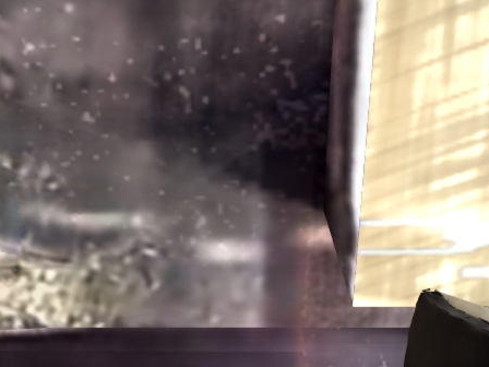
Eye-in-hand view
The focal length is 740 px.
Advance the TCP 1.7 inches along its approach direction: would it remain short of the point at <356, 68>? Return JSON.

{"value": true}

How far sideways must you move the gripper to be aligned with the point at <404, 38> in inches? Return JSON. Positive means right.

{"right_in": 2.1}

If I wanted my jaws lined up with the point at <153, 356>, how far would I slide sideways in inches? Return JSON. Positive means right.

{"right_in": 0.3}

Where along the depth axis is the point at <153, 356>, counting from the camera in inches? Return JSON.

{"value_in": 9.3}

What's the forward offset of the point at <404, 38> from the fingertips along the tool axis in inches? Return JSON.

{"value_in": 2.0}

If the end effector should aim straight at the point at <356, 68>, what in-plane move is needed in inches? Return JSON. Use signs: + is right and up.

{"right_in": 1.9, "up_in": 0.7}

